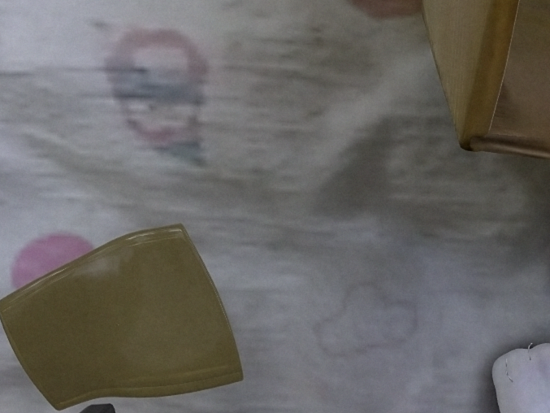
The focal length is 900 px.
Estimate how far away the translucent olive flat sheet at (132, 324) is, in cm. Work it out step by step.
Physical span ~ 4.5 cm
Edges: (19, 362), (219, 295)
Span in pixels = sqrt((219 - 19)**2 + (362 - 295)**2) = 211 px
Distance from the camera = focal length * physical span / span in pixels = 900 * 4.5 / 211 = 19.2 cm
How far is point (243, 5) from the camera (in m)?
0.196
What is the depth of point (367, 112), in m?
0.197
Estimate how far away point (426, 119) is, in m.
0.200
